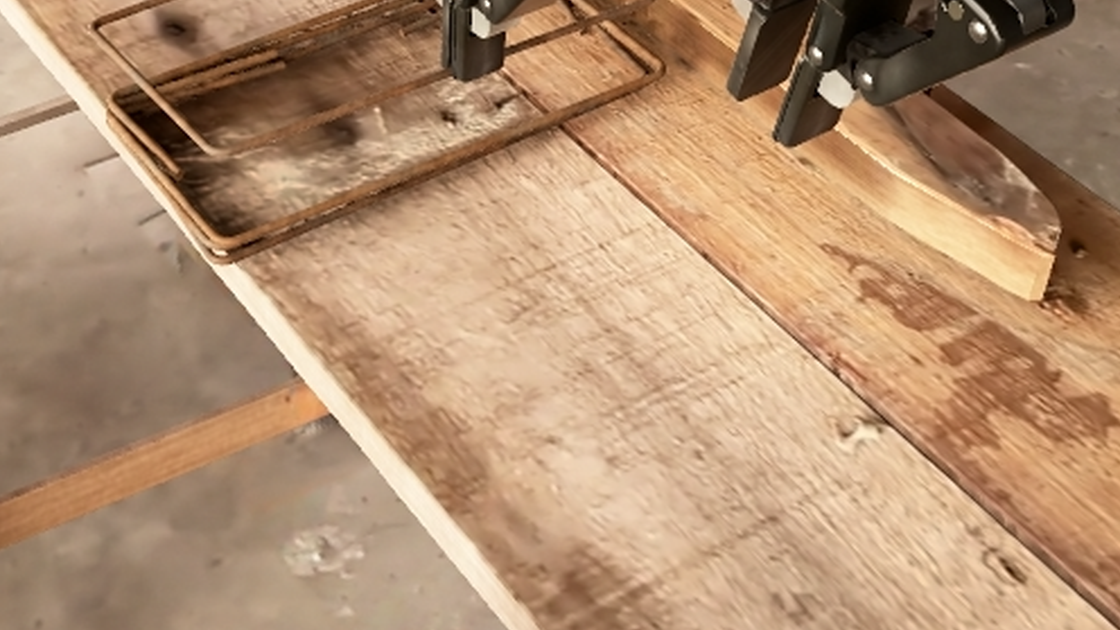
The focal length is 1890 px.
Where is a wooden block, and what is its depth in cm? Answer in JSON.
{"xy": [990, 215], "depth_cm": 70.8}
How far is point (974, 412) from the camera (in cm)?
66.5
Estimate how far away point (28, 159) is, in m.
1.953
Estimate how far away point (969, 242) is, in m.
0.715
